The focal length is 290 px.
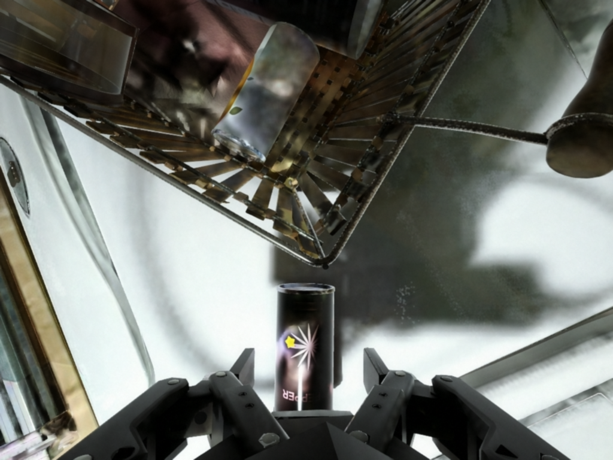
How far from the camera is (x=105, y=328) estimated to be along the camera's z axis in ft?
0.864

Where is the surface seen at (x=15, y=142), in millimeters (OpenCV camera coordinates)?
(-295, -89, 293)

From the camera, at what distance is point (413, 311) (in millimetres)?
229

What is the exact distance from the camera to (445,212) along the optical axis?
235mm

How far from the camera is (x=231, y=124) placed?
0.190 m

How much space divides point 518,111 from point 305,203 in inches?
7.60

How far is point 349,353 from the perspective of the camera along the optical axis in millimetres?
228

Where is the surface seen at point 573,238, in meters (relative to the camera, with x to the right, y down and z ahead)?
(0.213, 0.006, 0.231)

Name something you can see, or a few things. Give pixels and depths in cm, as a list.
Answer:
- dark cylindrical container (309, 318): 18.9 cm

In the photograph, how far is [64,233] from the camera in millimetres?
269

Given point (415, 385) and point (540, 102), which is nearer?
point (415, 385)

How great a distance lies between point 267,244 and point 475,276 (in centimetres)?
16.9

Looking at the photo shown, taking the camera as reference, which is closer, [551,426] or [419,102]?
[419,102]

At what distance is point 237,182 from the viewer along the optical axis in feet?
0.618

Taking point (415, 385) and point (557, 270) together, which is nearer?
point (415, 385)

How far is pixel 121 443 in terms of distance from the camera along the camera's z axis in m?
0.084

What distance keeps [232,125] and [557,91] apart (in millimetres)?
268

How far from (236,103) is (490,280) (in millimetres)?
232
